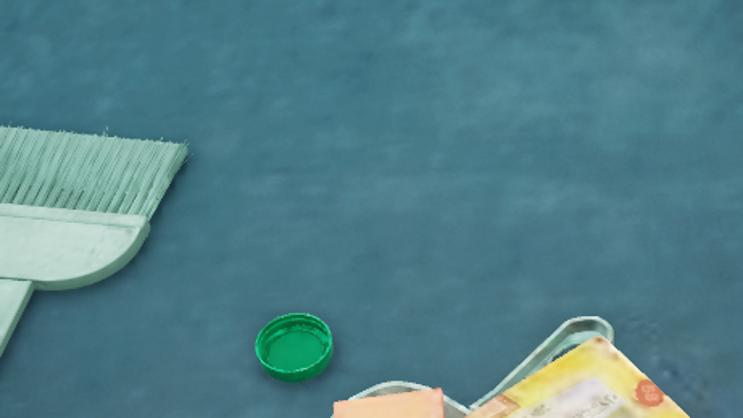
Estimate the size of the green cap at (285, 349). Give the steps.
Real size ≈ 3.8 cm
Opposite edges: (258, 355), (331, 340)
Size in pixels = √((331 - 258)² + (355 - 340)²) = 75 px
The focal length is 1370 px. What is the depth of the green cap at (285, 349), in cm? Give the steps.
Depth = focal length · real size / size in pixels = 1370 · 3.8 / 75 = 69.4 cm
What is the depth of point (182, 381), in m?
0.69
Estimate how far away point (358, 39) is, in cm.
86.7
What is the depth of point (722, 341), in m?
0.71
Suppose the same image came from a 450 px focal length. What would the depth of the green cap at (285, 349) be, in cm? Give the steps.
Depth = focal length · real size / size in pixels = 450 · 3.8 / 75 = 22.8 cm
